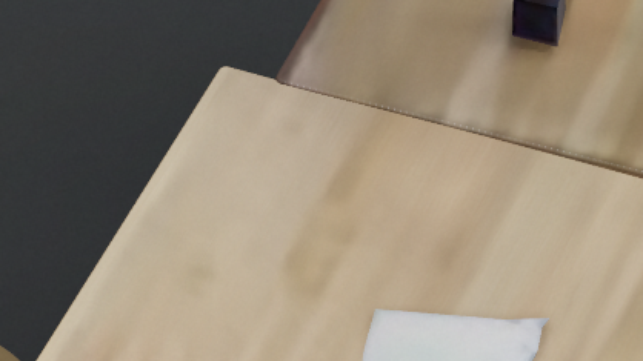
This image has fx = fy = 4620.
### Can you tell how far the spot at pixel column 389, row 105 is from the camera? No need to be exact. Tell me briefly.
4.8 m from the camera.

### Based on this photo, what's the distance between the spot at pixel column 156, row 311 and the spot at pixel column 416, row 112? No need to be exact. Tell me briefly.
Estimated: 0.4 m.

### Guess how far the spot at pixel column 156, row 311 is from the lens. No need to be exact. Tell me briefly.
4.6 m.

### Is the spot at pixel column 416, row 112 more than 2.2 m from where the picture was taken? Return a boolean.
true

### I'd like the distance from the camera to the spot at pixel column 516, row 178. No need to be exact. Tell me briefly.
Somewhere near 4.7 m.

